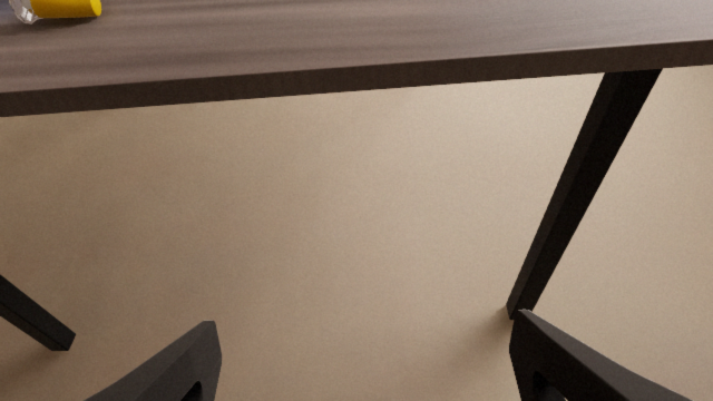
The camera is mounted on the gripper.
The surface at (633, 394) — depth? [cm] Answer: 6.8 centimeters
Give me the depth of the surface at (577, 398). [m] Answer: 0.080 meters
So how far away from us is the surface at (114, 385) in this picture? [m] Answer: 0.078 meters
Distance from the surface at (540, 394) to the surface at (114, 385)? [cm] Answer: 8.8 centimeters
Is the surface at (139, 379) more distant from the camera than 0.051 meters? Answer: Yes
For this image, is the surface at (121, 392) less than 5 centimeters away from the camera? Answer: No
